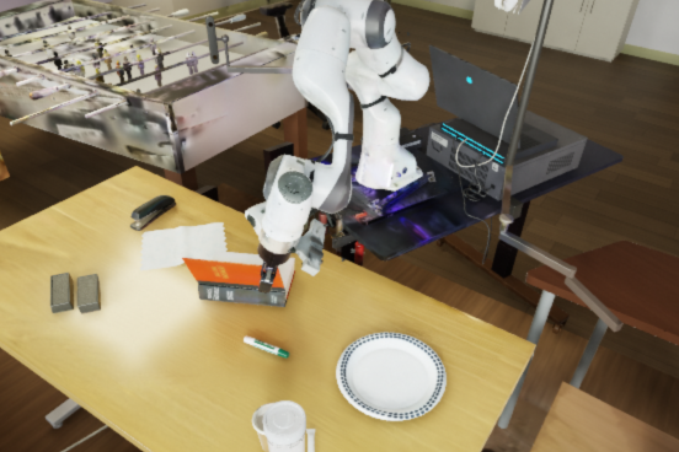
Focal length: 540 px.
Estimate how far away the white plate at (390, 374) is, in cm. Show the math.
Real span: about 26.1 cm
Opposite edges: (337, 377), (446, 377)
Span in pixels = 446 - 337 = 109 px
Depth = focal length * real span / span in pixels = 540 * 26.1 / 109 = 129.3 cm
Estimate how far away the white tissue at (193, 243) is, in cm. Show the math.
Real span: about 24.6 cm
Opposite edges: (140, 252), (224, 238)
Span in pixels = sqrt((224 - 140)^2 + (252 - 238)^2) = 85 px
Depth = focal length * real span / span in pixels = 540 * 24.6 / 85 = 156.3 cm
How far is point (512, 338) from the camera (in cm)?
143.7
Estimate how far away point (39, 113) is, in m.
2.190
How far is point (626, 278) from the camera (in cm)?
165.5
